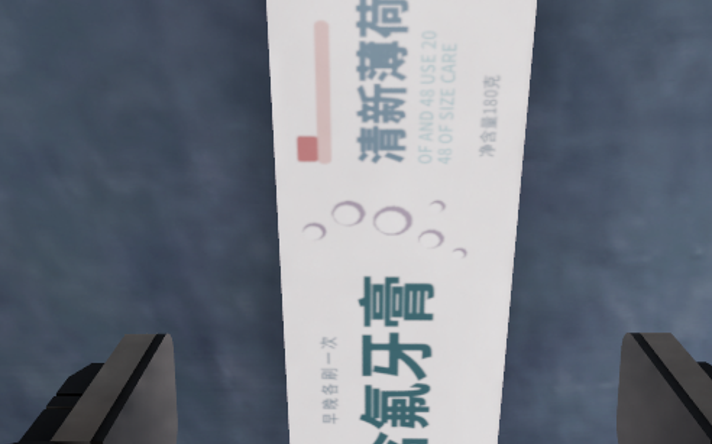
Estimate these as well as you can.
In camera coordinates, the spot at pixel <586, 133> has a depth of 24.3cm.
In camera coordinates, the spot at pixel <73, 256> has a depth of 26.6cm.
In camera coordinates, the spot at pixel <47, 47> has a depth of 23.3cm.
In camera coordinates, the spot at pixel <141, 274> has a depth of 26.9cm.
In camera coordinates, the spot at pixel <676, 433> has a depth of 12.0cm.
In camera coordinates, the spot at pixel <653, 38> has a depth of 22.8cm.
